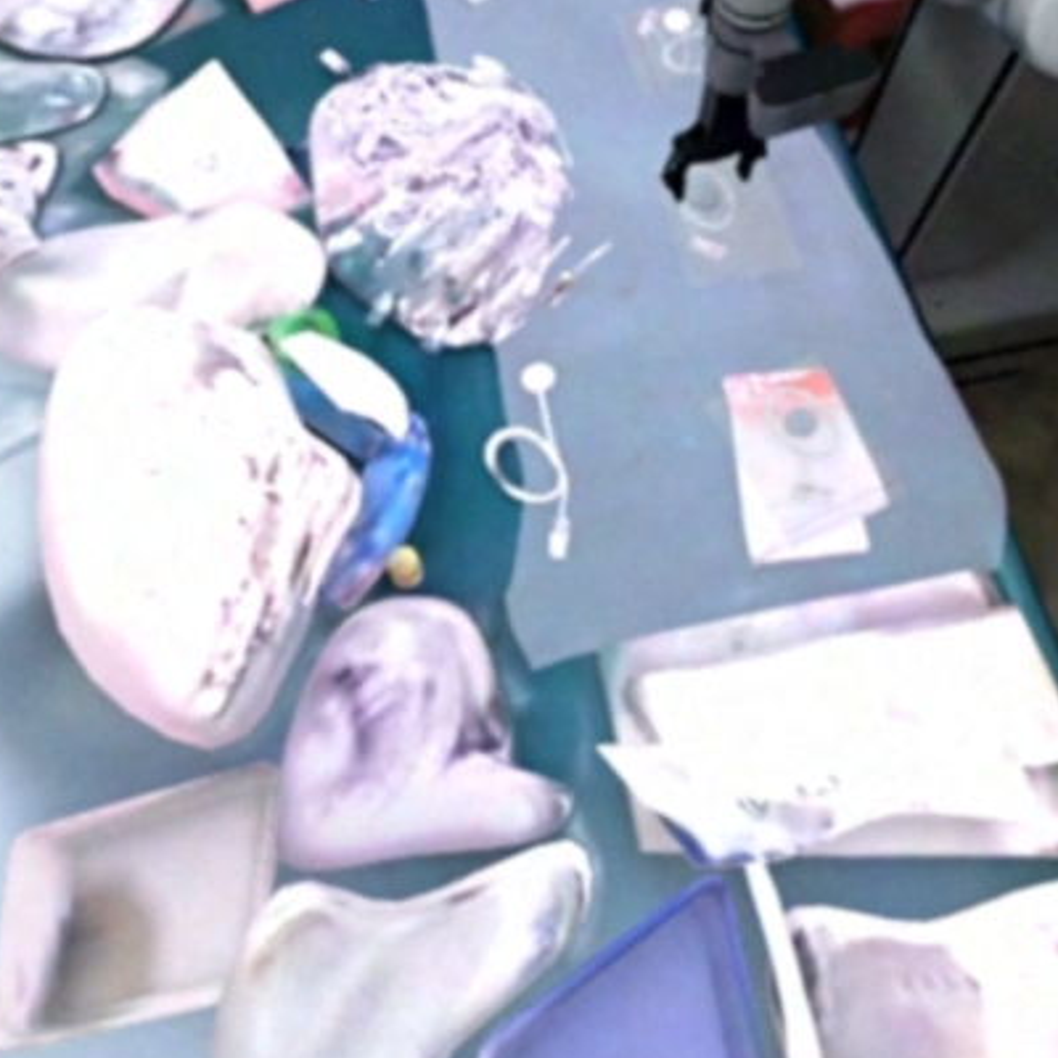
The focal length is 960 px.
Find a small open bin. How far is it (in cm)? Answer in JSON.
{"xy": [70, 929], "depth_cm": 71.2}
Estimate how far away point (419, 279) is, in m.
0.868
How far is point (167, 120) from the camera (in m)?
0.980
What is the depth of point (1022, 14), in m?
0.614
